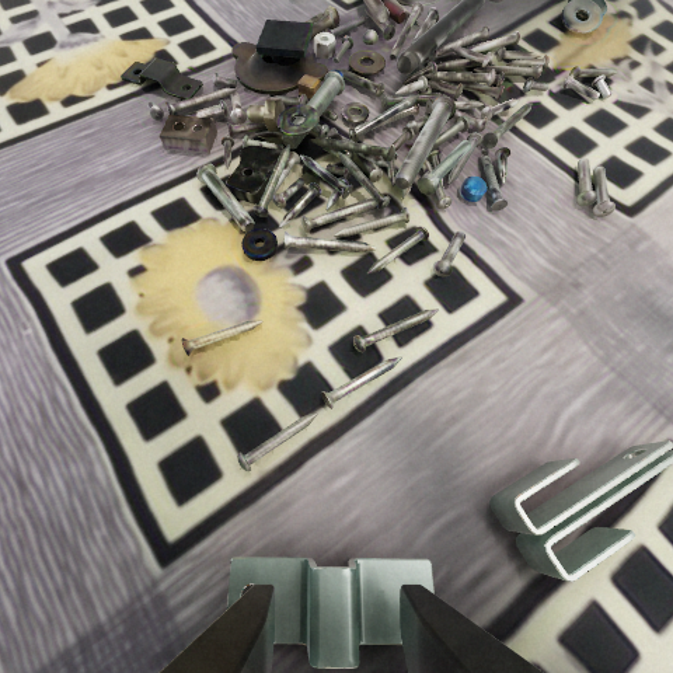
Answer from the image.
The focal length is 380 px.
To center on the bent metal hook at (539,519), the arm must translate right.
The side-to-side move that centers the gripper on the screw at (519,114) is 3.1 inches to the right.
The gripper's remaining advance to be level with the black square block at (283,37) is 2.7 inches.
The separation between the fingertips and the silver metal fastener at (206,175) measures 5.3 inches.
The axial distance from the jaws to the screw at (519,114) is 2.8 inches.
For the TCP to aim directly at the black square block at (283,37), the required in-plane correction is 0.6 inches to the left and 7.1 inches up.
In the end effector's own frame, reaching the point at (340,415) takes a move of 0.1 inches to the right, 1.3 inches up and 1.2 inches forward.
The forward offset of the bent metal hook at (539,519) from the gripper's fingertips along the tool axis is 0.5 inches.
